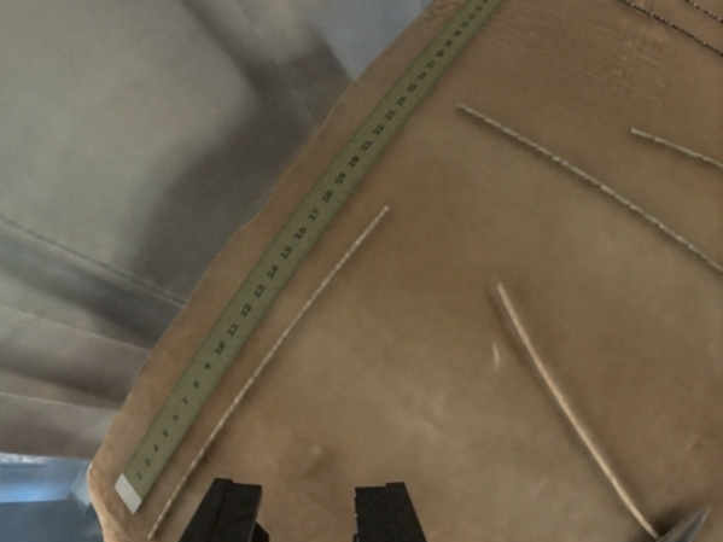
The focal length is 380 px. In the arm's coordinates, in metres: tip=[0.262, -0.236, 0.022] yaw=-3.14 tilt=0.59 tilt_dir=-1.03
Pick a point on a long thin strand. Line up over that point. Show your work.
Long thin strand: at (677, 237)
Spot straight below the gripper: (357, 486)
Error right in the picture ~ 0.132 m
Error up in the picture ~ 0.081 m
Picture right, in the arm's axes = (cos(yaw), sin(yaw)) = (cos(-3.14), sin(-3.14)) = (-1.000, -0.002)
Picture up, in the arm's axes = (-sin(yaw), cos(yaw)) = (0.002, -1.000)
Move = error right * picture right + error up * picture up = 0.132 * (-1.000, -0.002) + 0.081 * (0.002, -1.000) = (-0.132, -0.081) m
Goal = tip + move = (0.262, -0.236) + (-0.132, -0.081) = (0.130, -0.317) m
Distance to move = sqrt((-0.132)**2 + (-0.081)**2) = 0.155 m
Already lined up (within 0.02 m)? 0.155 >= 0.02, so no
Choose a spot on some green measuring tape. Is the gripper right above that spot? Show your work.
Green measuring tape: at (144, 462)
Spot straight below the gripper: (357, 486)
Error right in the picture ~ -0.105 m
Error up in the picture ~ -0.004 m
Picture right, in the arm's axes = (cos(yaw), sin(yaw)) = (cos(-3.14), sin(-3.14)) = (-1.000, -0.002)
Picture up, in the arm's axes = (-sin(yaw), cos(yaw)) = (0.002, -1.000)
Move = error right * picture right + error up * picture up = -0.105 * (-1.000, -0.002) + (-0.004) * (0.002, -1.000) = (0.105, 0.004) m
Goal = tip + move = (0.262, -0.236) + (0.105, 0.004) = (0.367, -0.232) m
Distance to move = sqrt(0.105**2 + 0.004**2) = 0.105 m
Lined up (within 0.02 m)? 0.105 >= 0.02, so no
